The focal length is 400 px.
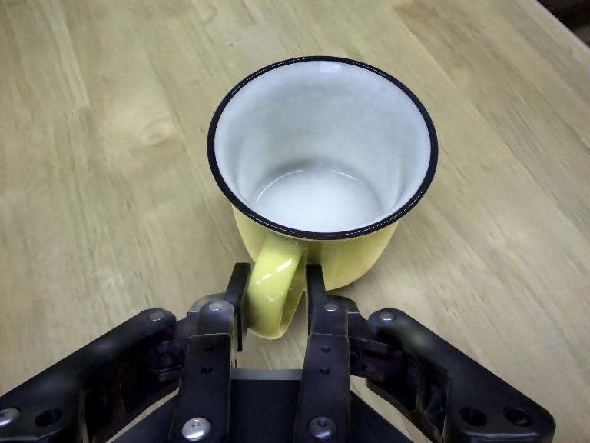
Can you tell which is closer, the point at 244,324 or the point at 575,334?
the point at 244,324

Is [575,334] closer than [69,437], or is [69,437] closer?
[69,437]

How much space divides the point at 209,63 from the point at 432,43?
0.581ft

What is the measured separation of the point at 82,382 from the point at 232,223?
14.9 cm

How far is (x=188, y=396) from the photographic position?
0.303 ft

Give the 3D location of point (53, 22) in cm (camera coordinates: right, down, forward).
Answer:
(-19.8, -16.3, 33.3)

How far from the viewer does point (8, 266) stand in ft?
0.771

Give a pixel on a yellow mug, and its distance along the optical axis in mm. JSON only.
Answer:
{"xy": [313, 198], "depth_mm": 243}

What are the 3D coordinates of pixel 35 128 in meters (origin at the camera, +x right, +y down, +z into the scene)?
(-0.180, -0.064, 0.282)

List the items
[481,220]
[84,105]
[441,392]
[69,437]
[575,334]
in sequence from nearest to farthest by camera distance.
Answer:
[69,437] → [441,392] → [575,334] → [481,220] → [84,105]

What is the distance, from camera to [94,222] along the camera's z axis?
248 millimetres

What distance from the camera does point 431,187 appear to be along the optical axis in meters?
0.260

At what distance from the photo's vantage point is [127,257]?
23.8 centimetres

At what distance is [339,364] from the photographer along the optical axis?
0.338 feet

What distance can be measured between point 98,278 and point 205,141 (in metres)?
0.111

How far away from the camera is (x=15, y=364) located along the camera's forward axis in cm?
21.0

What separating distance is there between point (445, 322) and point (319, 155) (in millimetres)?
120

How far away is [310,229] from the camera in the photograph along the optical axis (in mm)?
233
